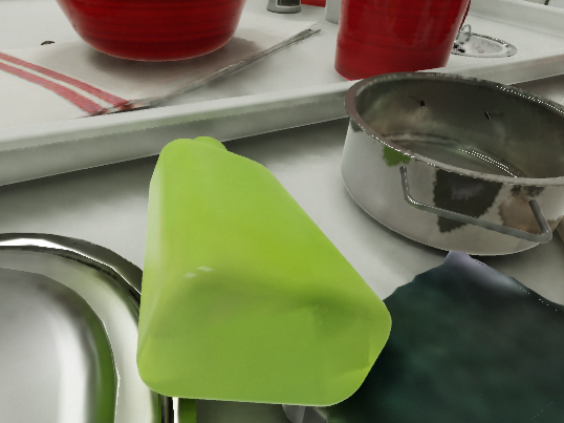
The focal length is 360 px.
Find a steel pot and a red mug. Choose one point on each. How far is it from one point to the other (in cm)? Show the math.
Steel pot: at (516, 169), depth ≈ 17.2 cm
Red mug: at (400, 12), depth ≈ 21.5 cm
Offset across the image ≈ 10.4 cm
Depth offset = 21.5 - 17.2 = 4.3 cm
Straight-line distance = sqrt(offset across the image^2 + depth offset^2) = sqrt(10.4^2 + 4.3^2) = 11.3 cm
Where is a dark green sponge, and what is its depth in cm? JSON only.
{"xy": [484, 351], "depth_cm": 8.2}
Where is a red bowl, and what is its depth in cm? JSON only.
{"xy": [174, 17], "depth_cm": 22.2}
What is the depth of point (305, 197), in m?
0.155
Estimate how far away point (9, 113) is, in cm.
16.5
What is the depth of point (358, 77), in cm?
24.9
